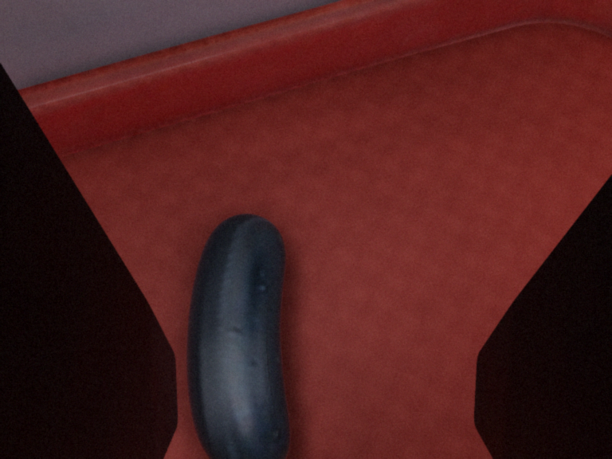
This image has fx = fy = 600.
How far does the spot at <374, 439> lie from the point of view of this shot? Looks like 16.0 cm.
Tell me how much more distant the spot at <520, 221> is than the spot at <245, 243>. by 2.6 cm
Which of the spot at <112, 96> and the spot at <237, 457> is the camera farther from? The spot at <112, 96> sits farther back.
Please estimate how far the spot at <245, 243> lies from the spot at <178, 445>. My estimate is 5.7 cm.
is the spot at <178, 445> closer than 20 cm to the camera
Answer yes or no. yes
